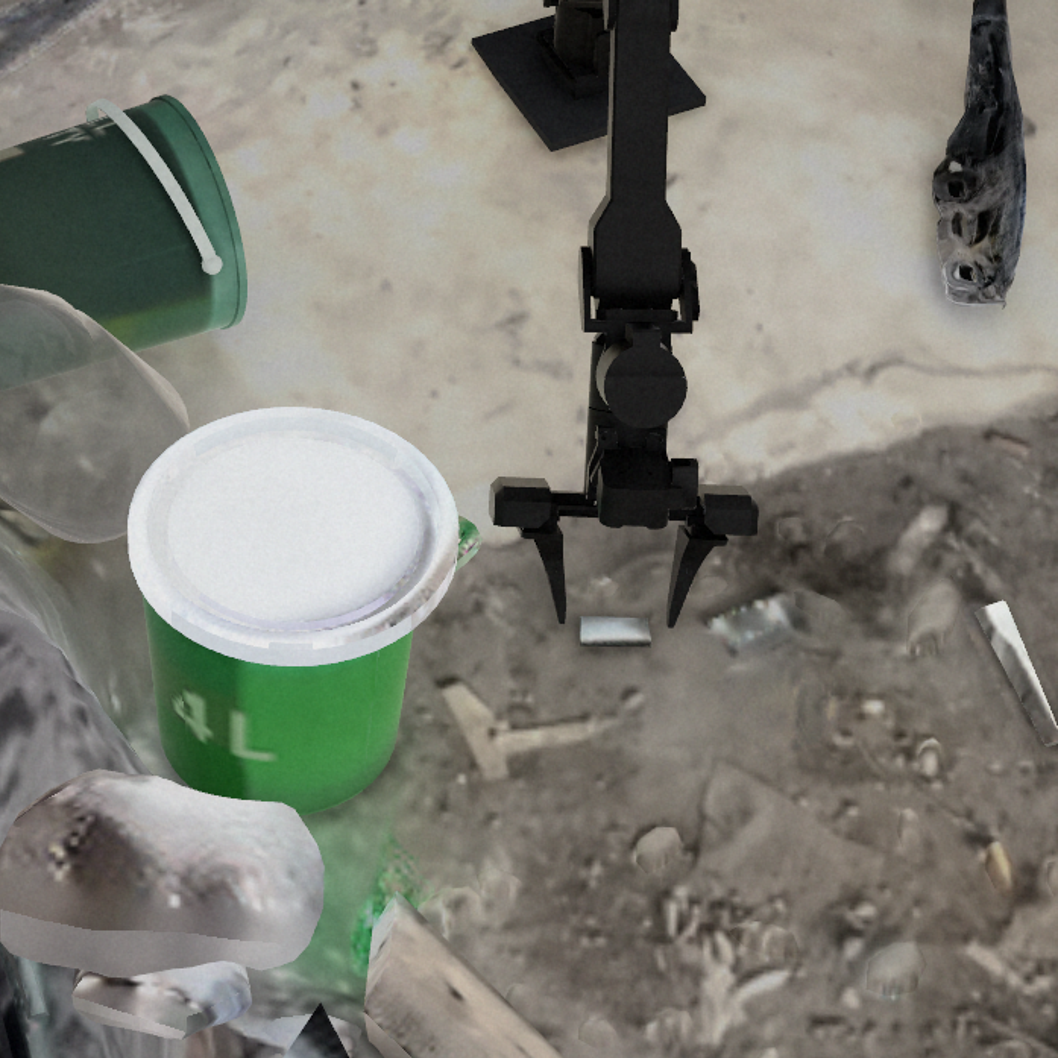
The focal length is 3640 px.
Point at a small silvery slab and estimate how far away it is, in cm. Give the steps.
Location: (629, 627)
Edges: (579, 631), (649, 632)
Apparent size = sqrt((649 - 579)**2 + (632 - 631)**2) = 70 px
Actual size ~ 5.0 cm
Depth = focal length * actual size / apparent size = 3640 * 5.0 / 70 = 260.0 cm
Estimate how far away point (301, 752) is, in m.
2.418
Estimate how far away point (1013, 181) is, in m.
2.833
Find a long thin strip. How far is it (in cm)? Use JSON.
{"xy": [1005, 642], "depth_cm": 261.9}
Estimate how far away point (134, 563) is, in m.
2.353
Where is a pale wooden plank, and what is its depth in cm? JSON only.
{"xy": [428, 1023], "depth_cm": 229.1}
